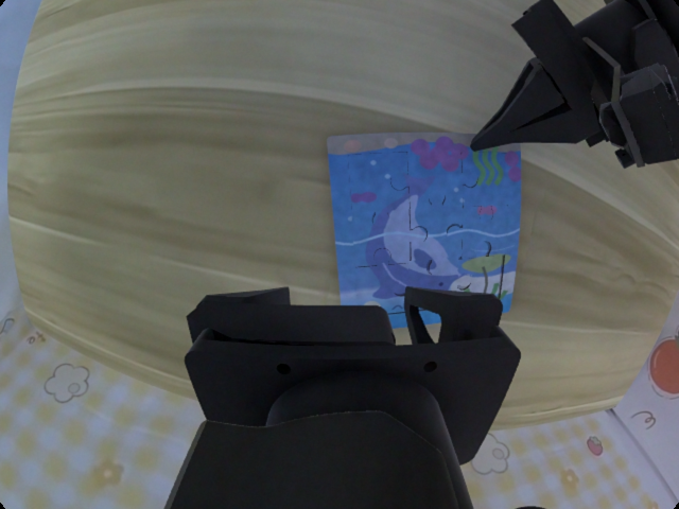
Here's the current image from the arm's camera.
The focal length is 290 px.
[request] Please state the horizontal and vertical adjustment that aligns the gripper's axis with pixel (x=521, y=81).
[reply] Adjust 11.5 cm right and 14.6 cm up.
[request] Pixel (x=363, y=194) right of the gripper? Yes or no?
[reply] Yes.
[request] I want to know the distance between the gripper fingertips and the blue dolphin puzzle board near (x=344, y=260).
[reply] 3.5 cm in a straight line.
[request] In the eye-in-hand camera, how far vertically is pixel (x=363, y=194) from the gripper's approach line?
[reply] Pixel (x=363, y=194) is 6.0 cm up.
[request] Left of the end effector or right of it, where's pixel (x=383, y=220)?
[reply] Right for pixel (x=383, y=220).
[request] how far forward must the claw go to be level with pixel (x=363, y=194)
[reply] Still 3.3 cm.
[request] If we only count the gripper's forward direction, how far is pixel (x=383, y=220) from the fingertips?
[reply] Around 3.3 cm forward.
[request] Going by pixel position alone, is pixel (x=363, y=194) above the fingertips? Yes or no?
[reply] Yes.
